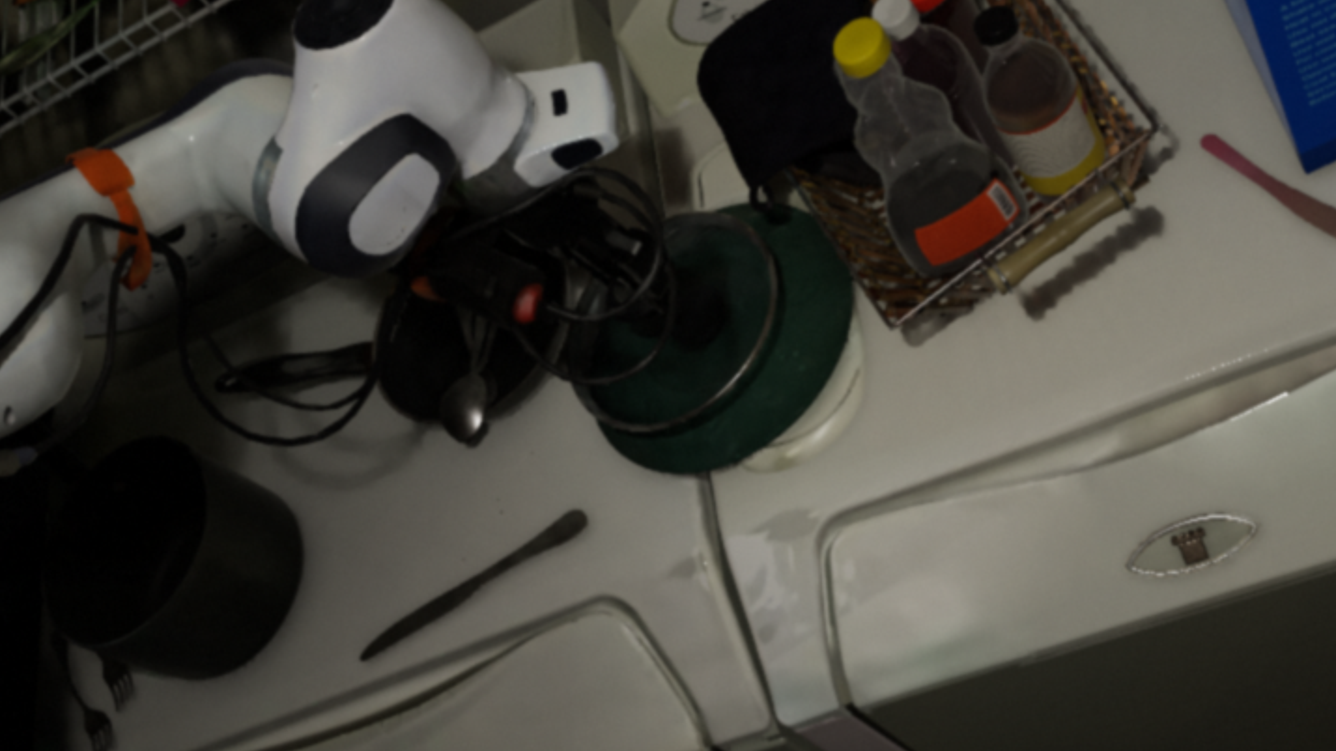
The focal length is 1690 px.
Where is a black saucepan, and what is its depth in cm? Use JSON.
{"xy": [157, 598], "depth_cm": 152.0}
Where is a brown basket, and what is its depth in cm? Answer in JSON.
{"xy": [1039, 245], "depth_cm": 110.4}
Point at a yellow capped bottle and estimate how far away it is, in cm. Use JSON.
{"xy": [950, 182], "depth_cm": 120.3}
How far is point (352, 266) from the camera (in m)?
1.029
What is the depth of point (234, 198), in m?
1.054
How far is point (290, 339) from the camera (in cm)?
159.1
